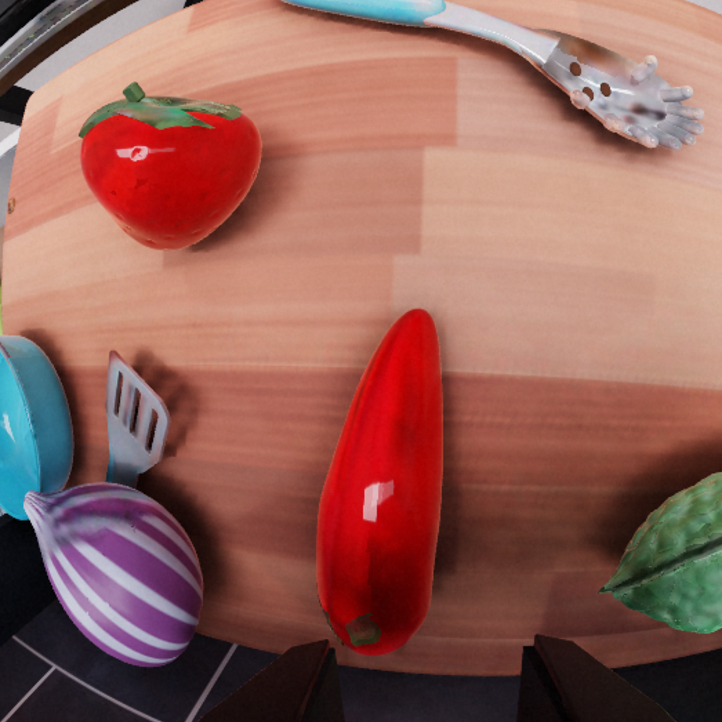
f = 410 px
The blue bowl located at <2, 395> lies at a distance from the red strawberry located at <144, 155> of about 0.153 m.
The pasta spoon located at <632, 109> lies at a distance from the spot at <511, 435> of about 0.095 m.
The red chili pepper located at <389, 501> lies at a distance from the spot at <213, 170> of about 0.078 m.
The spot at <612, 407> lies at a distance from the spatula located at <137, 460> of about 0.145 m.
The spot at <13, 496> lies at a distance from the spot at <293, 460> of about 0.140 m.
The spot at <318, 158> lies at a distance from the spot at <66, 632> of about 0.208 m.
